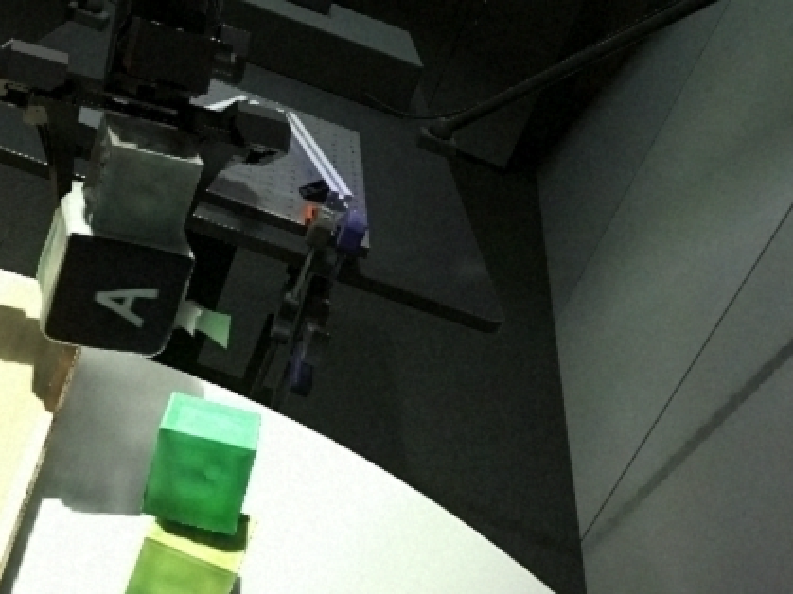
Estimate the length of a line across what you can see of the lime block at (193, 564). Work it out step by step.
True span: about 5.4 cm
Endpoints: (142, 543), (234, 582)
Span in the image = sqrt((234 - 142)^2 + (582 - 543)^2) = 100 px
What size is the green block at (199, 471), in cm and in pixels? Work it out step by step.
True span: about 7.4 cm
Endpoints: (186, 523), (217, 402)
Span in the image = sqrt((217 - 186)^2 + (523 - 402)^2) = 125 px
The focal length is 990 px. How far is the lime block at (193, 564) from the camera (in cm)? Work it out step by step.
Depth = focal length * true span / span in the image = 990 * 5.4 / 100 = 53.5 cm
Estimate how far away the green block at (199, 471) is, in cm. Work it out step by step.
Depth = focal length * true span / span in the image = 990 * 7.4 / 125 = 58.6 cm
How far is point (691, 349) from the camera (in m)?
1.999
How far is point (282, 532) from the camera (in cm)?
66.4
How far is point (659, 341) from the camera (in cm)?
220.4
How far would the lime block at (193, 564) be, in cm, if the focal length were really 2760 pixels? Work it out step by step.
Depth = focal length * true span / span in the image = 2760 * 5.4 / 100 = 149.0 cm
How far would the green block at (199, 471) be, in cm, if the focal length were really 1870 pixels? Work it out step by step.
Depth = focal length * true span / span in the image = 1870 * 7.4 / 125 = 110.7 cm
